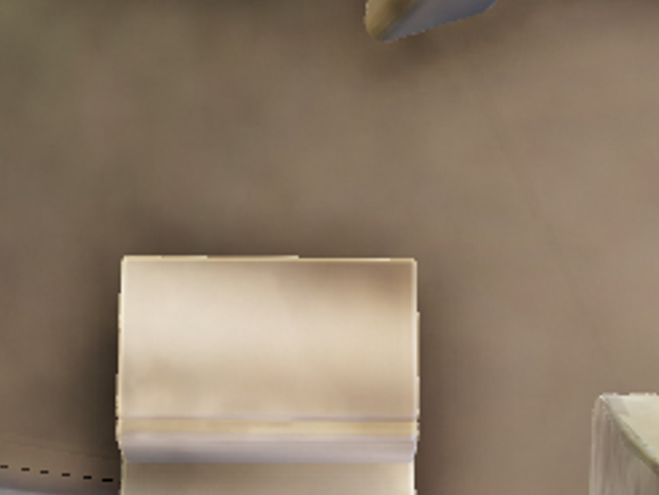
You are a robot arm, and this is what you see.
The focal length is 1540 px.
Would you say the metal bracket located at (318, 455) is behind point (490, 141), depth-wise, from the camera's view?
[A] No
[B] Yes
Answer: [A] No
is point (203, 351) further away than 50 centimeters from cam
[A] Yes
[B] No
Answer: [B] No
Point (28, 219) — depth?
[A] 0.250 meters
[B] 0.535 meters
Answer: [A] 0.250 meters
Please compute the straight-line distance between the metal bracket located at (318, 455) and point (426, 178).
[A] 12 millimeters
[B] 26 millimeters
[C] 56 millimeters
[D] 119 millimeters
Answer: [C] 56 millimeters
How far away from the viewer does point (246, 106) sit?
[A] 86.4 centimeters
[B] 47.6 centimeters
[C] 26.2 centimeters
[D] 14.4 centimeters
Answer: [C] 26.2 centimeters
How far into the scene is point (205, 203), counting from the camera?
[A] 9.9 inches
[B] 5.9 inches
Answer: [A] 9.9 inches
